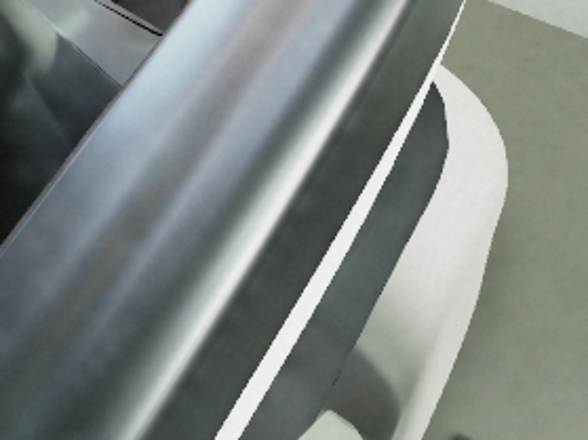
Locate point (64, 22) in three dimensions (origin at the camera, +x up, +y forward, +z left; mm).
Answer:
(80, 465, 92)

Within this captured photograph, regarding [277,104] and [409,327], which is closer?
[277,104]

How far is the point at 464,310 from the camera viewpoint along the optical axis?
57.85 inches

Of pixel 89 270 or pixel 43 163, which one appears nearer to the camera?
pixel 89 270

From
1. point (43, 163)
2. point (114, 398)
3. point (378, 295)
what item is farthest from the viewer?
point (378, 295)

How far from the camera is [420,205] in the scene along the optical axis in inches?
53.97

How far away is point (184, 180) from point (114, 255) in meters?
0.04

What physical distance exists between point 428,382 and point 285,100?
101.0 cm

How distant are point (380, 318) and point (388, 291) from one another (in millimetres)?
34

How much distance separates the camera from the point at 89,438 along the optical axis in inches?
13.92

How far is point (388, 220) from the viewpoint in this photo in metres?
1.36

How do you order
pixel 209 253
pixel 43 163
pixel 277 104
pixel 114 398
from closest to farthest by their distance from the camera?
pixel 114 398
pixel 209 253
pixel 277 104
pixel 43 163

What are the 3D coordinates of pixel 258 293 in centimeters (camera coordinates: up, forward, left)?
(-2.5, 40.1, 1.2)

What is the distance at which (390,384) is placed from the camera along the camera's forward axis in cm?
127.3

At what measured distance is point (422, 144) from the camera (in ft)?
4.62

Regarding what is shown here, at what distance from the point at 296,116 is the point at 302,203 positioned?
0.099 feet

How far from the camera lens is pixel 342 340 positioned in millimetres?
1289

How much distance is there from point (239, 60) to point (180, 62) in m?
0.02

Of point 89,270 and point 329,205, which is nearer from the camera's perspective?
point 89,270

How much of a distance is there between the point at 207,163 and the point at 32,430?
0.11 meters

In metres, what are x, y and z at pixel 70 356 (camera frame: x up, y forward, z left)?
(-0.043, 0.364, 0.069)

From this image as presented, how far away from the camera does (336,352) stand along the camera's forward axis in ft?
4.21

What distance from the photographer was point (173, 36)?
43.0cm
